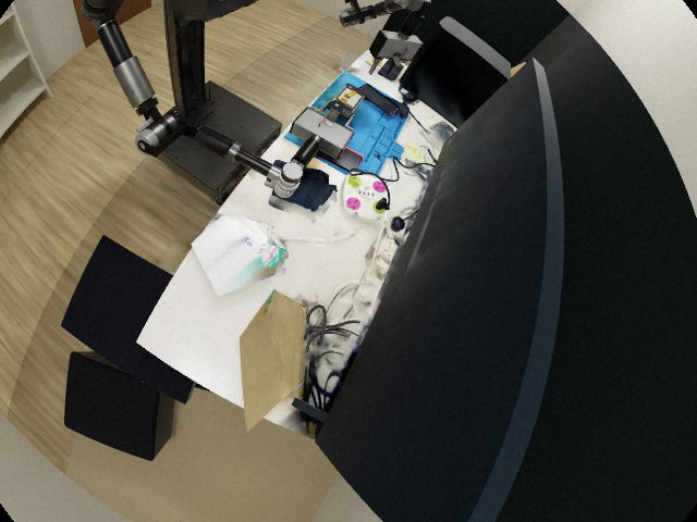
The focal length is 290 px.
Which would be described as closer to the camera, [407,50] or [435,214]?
[435,214]

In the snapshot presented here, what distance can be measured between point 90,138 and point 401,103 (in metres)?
1.96

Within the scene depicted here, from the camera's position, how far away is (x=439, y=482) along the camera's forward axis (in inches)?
8.84

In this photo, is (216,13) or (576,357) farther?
(216,13)

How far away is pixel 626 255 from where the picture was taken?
314 mm

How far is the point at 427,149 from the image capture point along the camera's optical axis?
99.0 cm

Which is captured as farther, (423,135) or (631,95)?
(423,135)

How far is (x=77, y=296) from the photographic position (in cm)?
56.2

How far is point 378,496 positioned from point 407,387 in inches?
6.34

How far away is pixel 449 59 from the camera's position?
86.0cm

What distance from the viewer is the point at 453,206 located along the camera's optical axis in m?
0.59

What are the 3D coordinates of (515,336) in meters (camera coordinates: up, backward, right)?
(-0.077, -0.259, 0.171)

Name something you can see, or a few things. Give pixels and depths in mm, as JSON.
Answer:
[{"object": "black phone cover", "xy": [371, 96], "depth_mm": 964}, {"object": "flat cardboard", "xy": [284, 360], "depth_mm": 641}, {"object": "large black screen", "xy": [417, 369], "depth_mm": 392}]

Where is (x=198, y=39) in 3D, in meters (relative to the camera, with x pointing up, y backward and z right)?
(0.881, -0.820, -0.596)

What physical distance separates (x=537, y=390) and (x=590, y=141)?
618 millimetres

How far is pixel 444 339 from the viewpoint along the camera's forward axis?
1.227 feet

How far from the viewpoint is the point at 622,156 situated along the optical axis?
14.76 inches

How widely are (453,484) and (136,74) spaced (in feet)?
2.88
